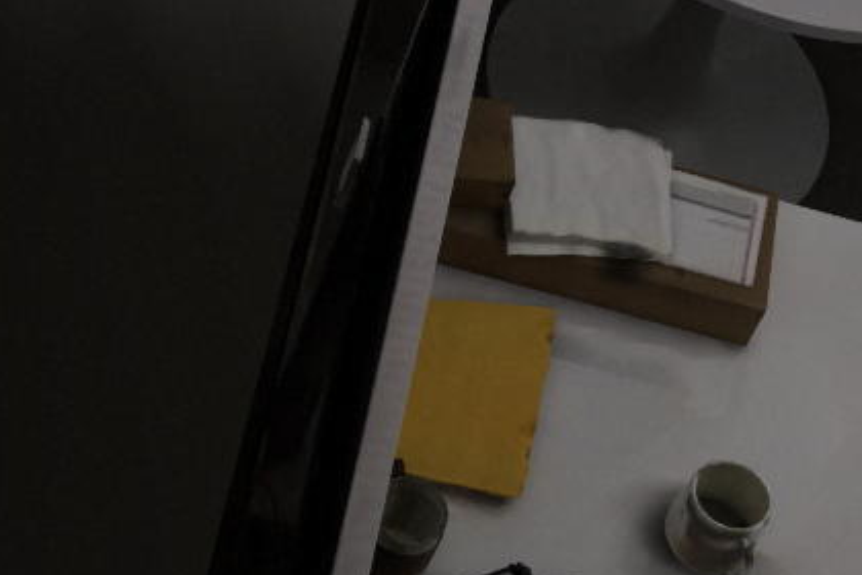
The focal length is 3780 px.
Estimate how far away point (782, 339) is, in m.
4.560
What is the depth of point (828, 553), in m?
4.393
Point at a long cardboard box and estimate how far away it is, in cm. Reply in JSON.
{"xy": [719, 292], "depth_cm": 447.2}
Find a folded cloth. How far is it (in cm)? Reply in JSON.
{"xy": [629, 218], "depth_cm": 447.8}
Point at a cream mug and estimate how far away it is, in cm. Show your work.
Position in the image: (737, 512)
Opposite edges: (695, 570), (748, 466)
Size in the image = √((748 − 695)² + (570 − 466)²) = 117 px
Physical size ≈ 13.3 cm
Depth = focal length × physical size ÷ size in the image = 3780 × 13.3 ÷ 117 = 429.7 cm
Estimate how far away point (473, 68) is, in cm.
392.6
